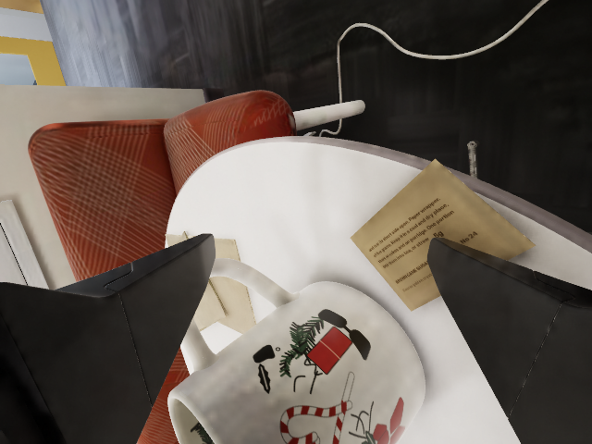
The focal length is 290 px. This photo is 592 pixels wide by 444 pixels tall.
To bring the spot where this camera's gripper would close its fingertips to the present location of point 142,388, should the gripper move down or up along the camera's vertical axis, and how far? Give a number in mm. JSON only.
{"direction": "down", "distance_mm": 31}

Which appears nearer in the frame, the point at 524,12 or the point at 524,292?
the point at 524,292

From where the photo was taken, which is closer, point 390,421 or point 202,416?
point 202,416

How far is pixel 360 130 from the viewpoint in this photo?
0.920 metres

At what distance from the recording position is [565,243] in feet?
0.332

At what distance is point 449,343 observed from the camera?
14.3 cm

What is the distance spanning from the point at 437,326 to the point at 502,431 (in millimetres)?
55

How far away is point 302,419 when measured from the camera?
110mm

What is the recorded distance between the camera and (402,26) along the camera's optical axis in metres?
0.749

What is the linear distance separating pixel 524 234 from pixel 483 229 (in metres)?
0.014

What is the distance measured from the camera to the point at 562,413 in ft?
0.198

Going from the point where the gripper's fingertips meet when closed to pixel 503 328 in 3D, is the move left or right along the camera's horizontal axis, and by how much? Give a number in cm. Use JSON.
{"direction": "right", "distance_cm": 4.4}

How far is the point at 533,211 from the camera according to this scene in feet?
0.348

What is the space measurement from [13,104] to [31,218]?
351mm

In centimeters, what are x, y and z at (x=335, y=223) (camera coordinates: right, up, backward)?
(2.4, -0.1, -17.2)

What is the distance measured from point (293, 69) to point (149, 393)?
1126 mm

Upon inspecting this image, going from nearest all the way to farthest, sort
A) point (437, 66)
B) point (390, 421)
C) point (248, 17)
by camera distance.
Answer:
1. point (390, 421)
2. point (437, 66)
3. point (248, 17)

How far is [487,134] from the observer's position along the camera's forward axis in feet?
2.266

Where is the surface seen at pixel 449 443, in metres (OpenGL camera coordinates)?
(0.086, -0.125, -0.161)

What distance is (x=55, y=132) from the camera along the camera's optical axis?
0.793m

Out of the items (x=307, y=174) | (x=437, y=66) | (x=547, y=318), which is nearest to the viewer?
(x=547, y=318)

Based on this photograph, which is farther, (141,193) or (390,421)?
(141,193)

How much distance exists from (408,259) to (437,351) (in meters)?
0.055

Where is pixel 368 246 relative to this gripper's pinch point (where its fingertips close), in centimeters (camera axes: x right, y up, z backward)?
(3.0, -0.3, -4.3)

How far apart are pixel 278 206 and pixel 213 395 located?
0.122 metres

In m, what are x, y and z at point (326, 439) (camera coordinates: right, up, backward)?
(0.012, -0.084, -0.110)

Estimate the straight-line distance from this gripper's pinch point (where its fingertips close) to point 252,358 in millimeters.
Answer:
60
